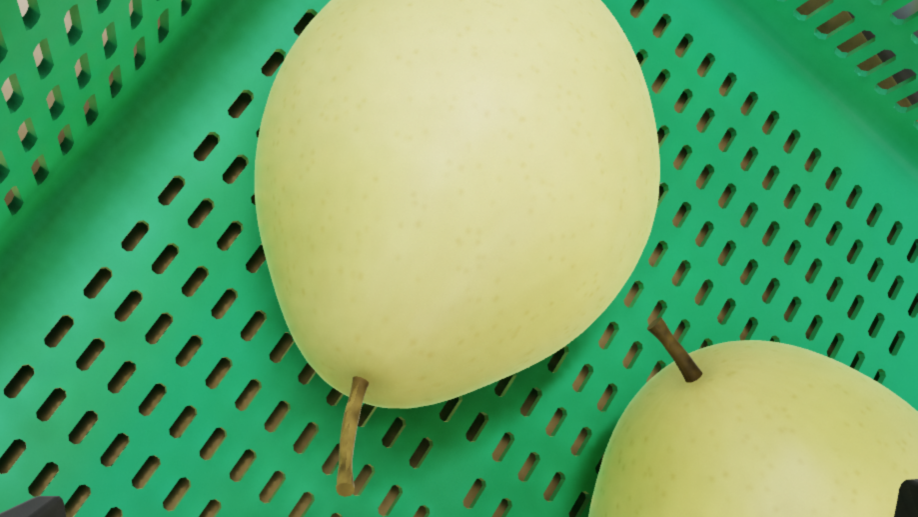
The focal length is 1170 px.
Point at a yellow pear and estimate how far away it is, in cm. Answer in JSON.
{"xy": [475, 199], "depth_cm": 17.8}
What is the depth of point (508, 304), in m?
0.185
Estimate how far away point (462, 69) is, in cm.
18.1
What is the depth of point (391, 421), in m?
0.244
